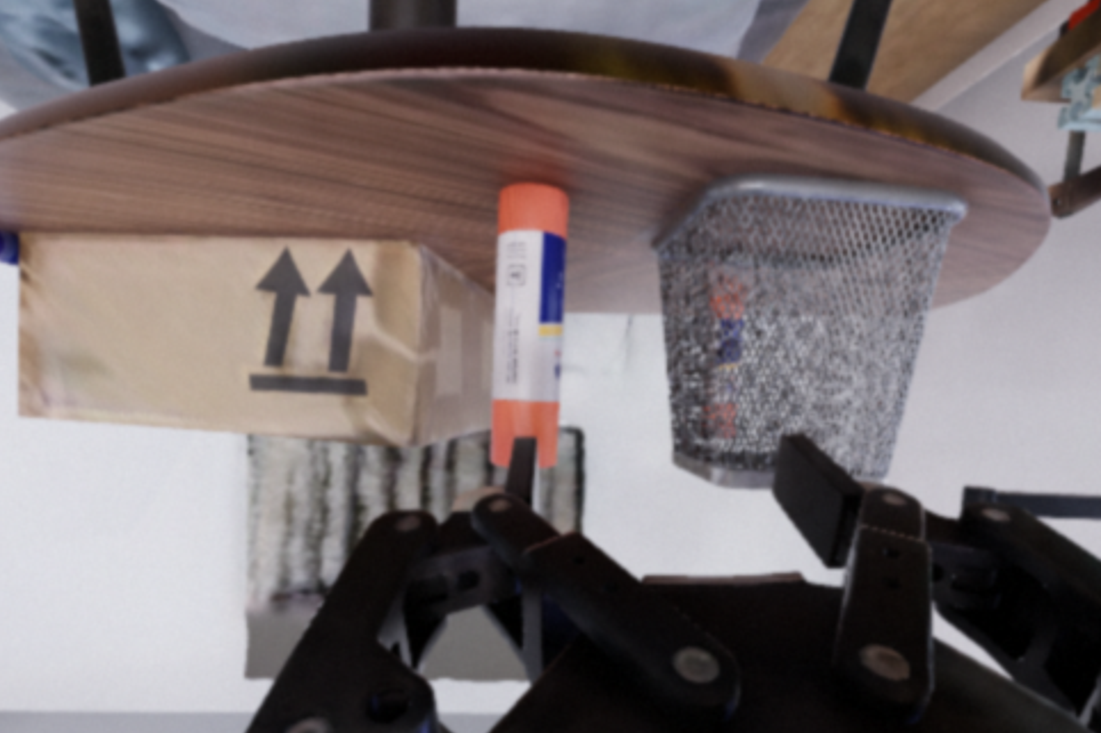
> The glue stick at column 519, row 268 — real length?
8 cm or so.
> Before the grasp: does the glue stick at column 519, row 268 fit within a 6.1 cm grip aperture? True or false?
True.
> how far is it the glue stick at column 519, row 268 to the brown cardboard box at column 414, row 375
Looks like 11 cm.
